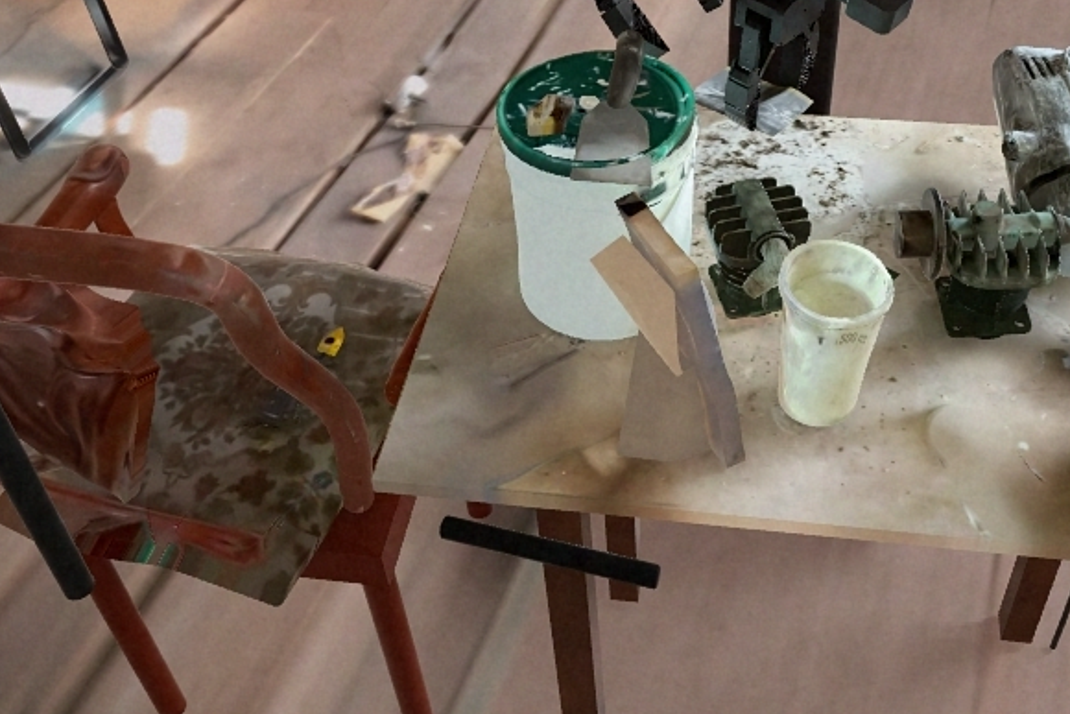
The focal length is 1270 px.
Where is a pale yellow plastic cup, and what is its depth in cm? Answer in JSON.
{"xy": [834, 309], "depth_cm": 111.7}
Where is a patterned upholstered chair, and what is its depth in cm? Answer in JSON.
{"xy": [189, 464], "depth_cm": 156.5}
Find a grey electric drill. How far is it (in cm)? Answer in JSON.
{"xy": [1046, 128], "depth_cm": 127.6}
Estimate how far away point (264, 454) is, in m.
1.570
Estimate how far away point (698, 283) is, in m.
0.980
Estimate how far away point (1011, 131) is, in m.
1.284
